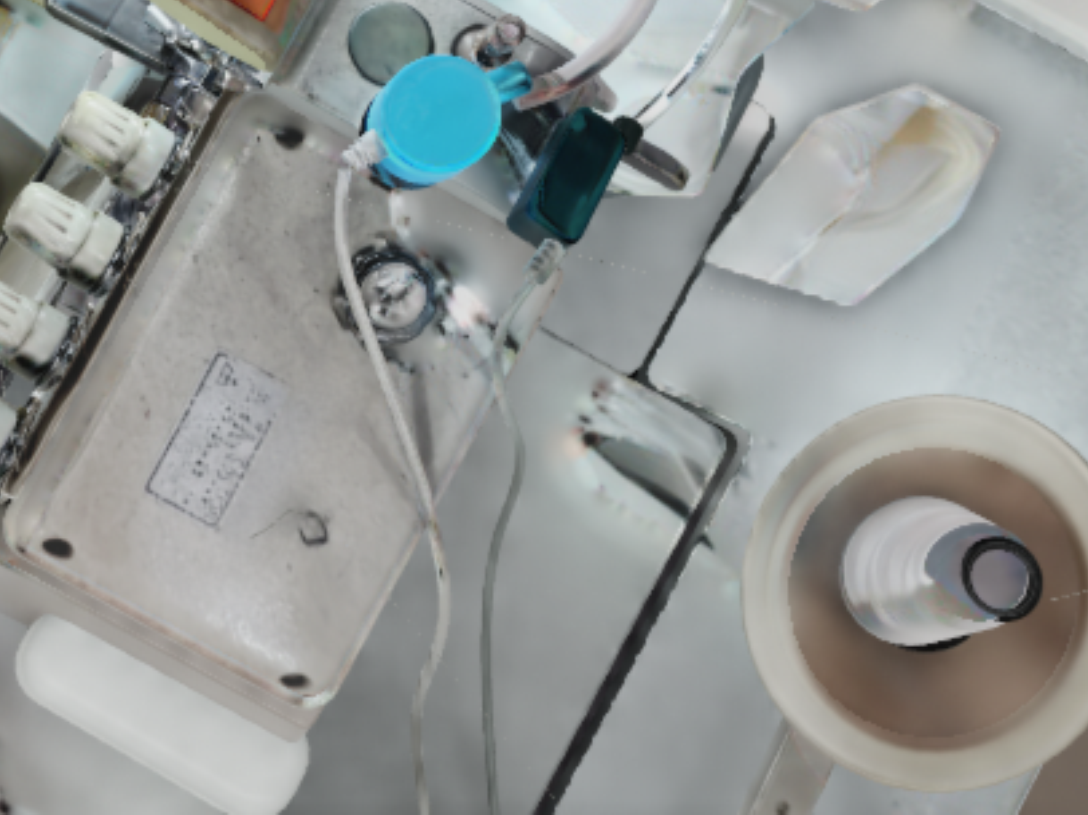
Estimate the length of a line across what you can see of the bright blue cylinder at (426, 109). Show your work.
Real span ≈ 3.6 cm
Opposite edges: (388, 82), (487, 152)
Apparent span = √((487 − 388)² + (152 − 82)²) = 121 px
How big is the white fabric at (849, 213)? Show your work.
Real span ≈ 9.3 cm
Opposite edges: (788, 287), (945, 98)
Apparent span = √((945 − 788)² + (287 − 98)²) = 246 px
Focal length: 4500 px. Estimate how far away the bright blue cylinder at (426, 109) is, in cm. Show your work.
Depth = focal length × real span ÷ apparent span = 4500 × 3.6 ÷ 121 = 133.9 cm
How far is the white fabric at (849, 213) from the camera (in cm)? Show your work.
Depth = focal length × real span ÷ apparent span = 4500 × 9.3 ÷ 246 = 170.1 cm
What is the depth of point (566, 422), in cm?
162.7
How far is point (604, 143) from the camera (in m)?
1.383
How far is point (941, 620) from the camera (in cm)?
137.0
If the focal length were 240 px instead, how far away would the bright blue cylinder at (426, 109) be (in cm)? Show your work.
Depth = focal length × real span ÷ apparent span = 240 × 3.6 ÷ 121 = 7.1 cm
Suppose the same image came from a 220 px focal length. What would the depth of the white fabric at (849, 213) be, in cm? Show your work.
Depth = focal length × real span ÷ apparent span = 220 × 9.3 ÷ 246 = 8.3 cm
